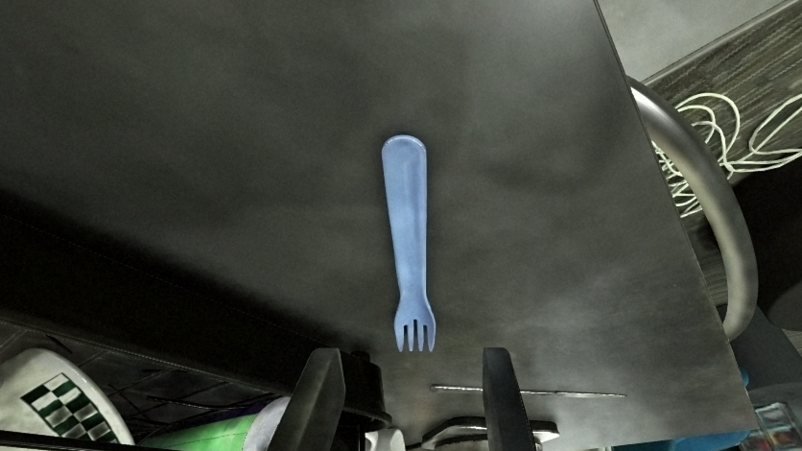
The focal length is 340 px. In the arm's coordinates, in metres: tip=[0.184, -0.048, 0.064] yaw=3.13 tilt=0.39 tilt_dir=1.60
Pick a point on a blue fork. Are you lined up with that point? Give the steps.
Blue fork: at (412, 215)
Spot straight below the gripper: (419, 212)
Gap right in the picture ≈ -0.003 m
Gap up in the picture ≈ -0.003 m
Picture right, in the arm's axes = (cos(yaw), sin(yaw)) = (cos(3.13), sin(3.13)) = (-1.000, 0.012)
Picture up, in the arm's axes = (-sin(yaw), cos(yaw)) = (-0.012, -1.000)
Move = gap right × picture right + gap up × picture up = -0.003 × (-1.000, 0.012) + (-0.003) × (-0.012, -1.000) = (0.003, 0.003) m
Goal = tip + move = (0.184, -0.048) + (0.003, 0.003) = (0.187, -0.045) m
Distance to move = √(0.003² + 0.003²) = 0.004 m
Lined up (within 0.02 m)? 0.004 < 0.02, so yes
